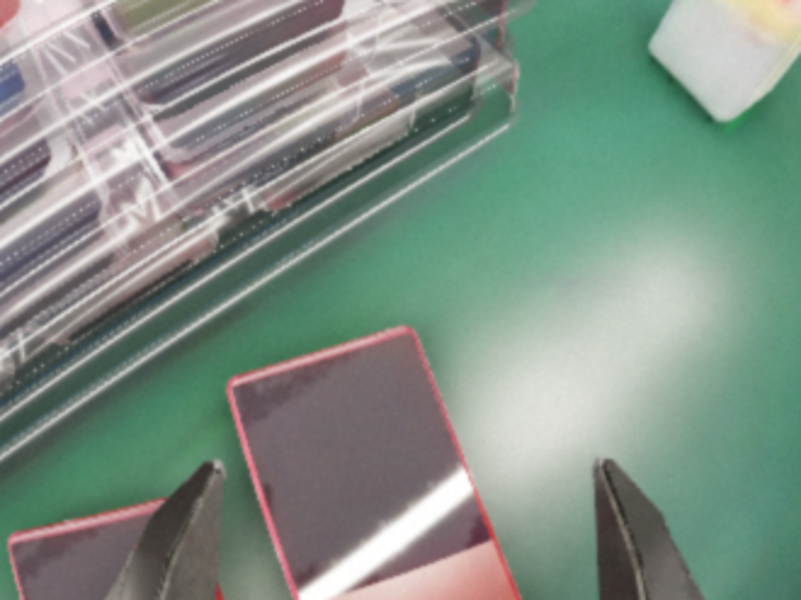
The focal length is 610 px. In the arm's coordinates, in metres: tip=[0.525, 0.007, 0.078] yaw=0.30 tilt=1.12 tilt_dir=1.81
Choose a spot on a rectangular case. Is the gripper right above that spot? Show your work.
Rectangular case: pixel (382, 530)
Going straight down, the gripper lands at: (388, 488)
Error right in the picture ≈ -0.002 m
Error up in the picture ≈ -0.012 m
Picture right, in the arm's axes = (cos(yaw), sin(yaw)) = (cos(0.30), sin(0.30)) = (0.955, 0.296)
Picture up, in the arm's axes = (-sin(yaw), cos(yaw)) = (-0.296, 0.955)
Move = error right × picture right + error up × picture up = -0.002 × (0.955, 0.296) + (-0.012) × (-0.296, 0.955) = (0.002, -0.012) m
Target = tip + move = (0.525, 0.007) + (0.002, -0.012) = (0.527, -0.005) m
Distance to move = √(0.002² + (-0.012)²) = 0.012 m
Lined up (within 0.02 m)? 0.012 < 0.02, so yes
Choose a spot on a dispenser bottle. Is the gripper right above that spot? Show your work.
Dispenser bottle: pixel (722, 44)
Going straight down, the gripper lands at: (388, 488)
Error right in the picture ≈ 0.139 m
Error up in the picture ≈ 0.172 m
Picture right, in the arm's axes = (cos(yaw), sin(yaw)) = (cos(0.30), sin(0.30)) = (0.955, 0.296)
Picture up, in the arm's axes = (-sin(yaw), cos(yaw)) = (-0.296, 0.955)
Move = error right × picture right + error up × picture up = 0.139 × (0.955, 0.296) + 0.172 × (-0.296, 0.955) = (0.082, 0.205) m
Target = tip + move = (0.525, 0.007) + (0.082, 0.205) = (0.607, 0.212) m
Distance to move = √(0.082² + 0.205²) = 0.221 m
Lined up (within 0.02 m)? 0.221 ≥ 0.02, so no
